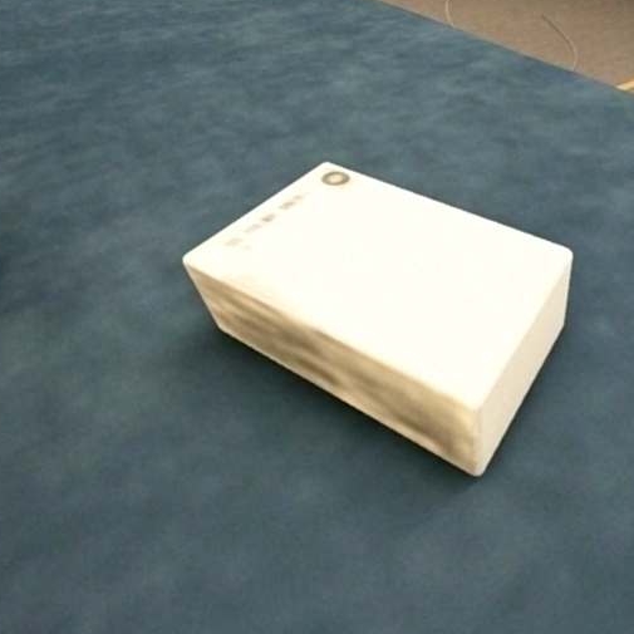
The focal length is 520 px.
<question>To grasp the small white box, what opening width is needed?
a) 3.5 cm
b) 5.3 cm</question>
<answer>b) 5.3 cm</answer>
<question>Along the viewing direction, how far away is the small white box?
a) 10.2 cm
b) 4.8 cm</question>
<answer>a) 10.2 cm</answer>
